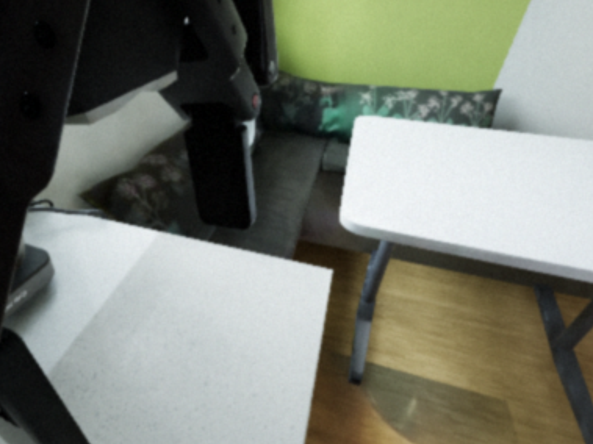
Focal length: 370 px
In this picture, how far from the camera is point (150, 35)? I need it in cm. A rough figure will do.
7 centimeters
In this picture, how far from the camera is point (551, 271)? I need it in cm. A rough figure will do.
96 centimeters
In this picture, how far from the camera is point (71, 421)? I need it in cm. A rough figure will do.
6 centimeters
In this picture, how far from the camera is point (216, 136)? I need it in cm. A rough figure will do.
12 centimeters
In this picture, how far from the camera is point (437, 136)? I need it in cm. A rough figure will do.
155 centimeters
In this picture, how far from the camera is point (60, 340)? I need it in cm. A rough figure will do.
38 centimeters
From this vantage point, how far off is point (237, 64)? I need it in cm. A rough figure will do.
9 centimeters
